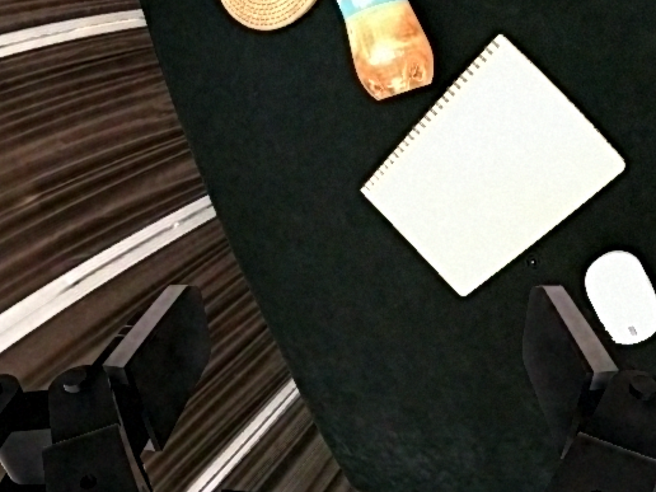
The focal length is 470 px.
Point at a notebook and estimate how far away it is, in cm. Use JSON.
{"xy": [440, 181], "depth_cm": 44.3}
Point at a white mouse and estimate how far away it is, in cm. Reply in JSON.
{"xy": [624, 279], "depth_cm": 38.0}
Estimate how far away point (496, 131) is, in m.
0.397
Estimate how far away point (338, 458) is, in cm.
76.7
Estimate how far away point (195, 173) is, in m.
1.126
